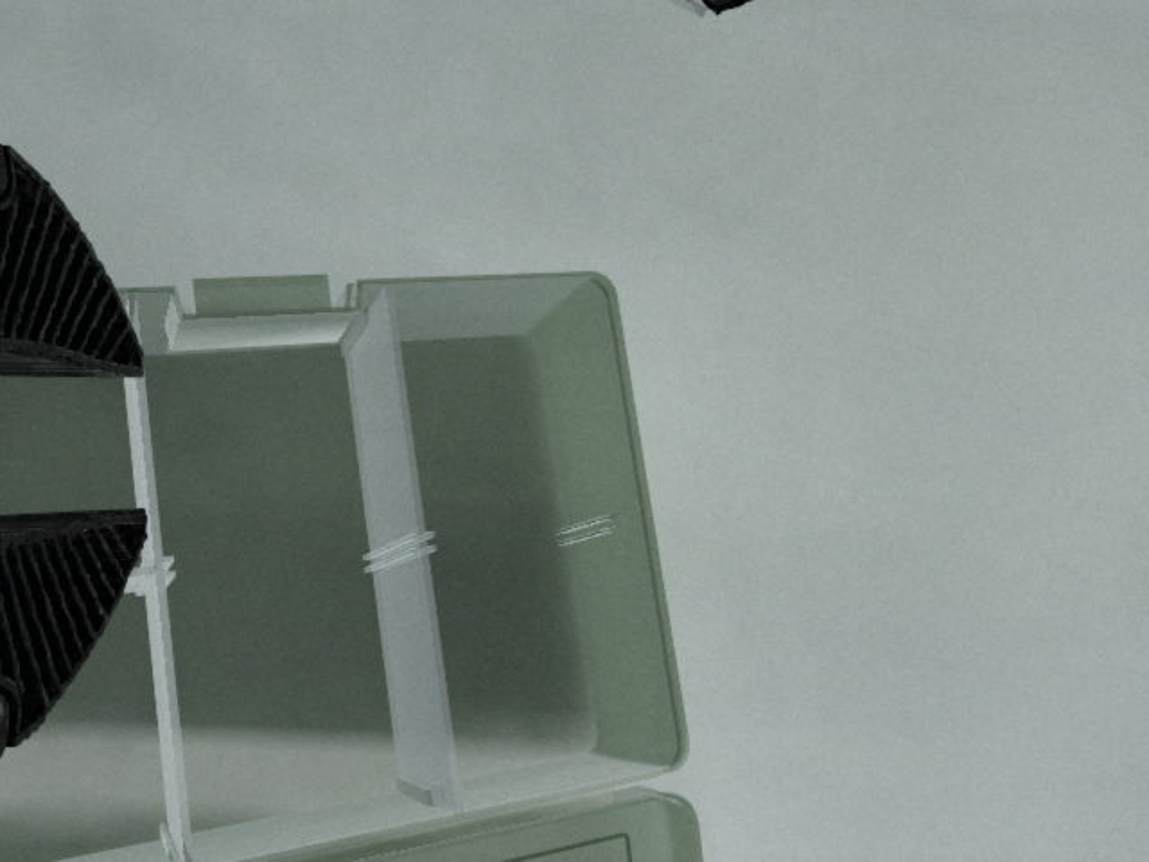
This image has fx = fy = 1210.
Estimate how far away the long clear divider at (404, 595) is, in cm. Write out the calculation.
True size ≈ 10.8 cm
Endpoints: (375, 300), (423, 786)
Apparent size = sqrt((423 - 375)^2 + (786 - 300)^2) = 488 px
Distance from the camera = focal length * true size / apparent size = 1210 * 10.8 / 488 = 26.8 cm
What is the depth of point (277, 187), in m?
0.307
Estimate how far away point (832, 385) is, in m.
0.358
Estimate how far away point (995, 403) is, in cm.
37.9
